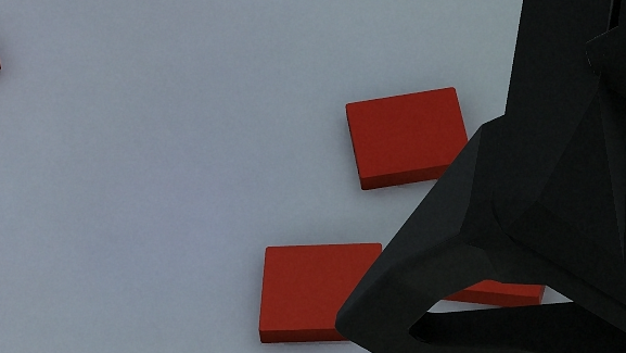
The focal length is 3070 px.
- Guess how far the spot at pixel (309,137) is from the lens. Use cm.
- 70.9 cm.
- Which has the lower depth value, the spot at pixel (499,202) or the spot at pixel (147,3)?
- The spot at pixel (499,202).
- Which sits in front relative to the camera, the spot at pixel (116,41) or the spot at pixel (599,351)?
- The spot at pixel (599,351).
